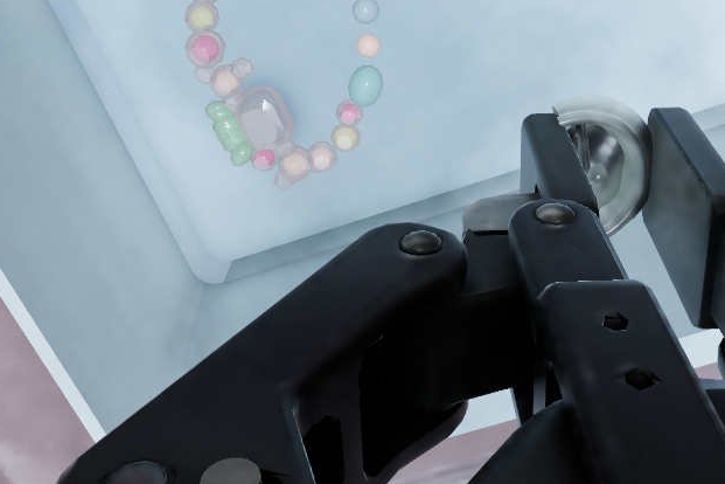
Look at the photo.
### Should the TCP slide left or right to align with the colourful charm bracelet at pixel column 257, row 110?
left

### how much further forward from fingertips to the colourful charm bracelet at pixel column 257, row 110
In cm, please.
11.9

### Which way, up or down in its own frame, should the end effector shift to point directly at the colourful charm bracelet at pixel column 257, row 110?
down

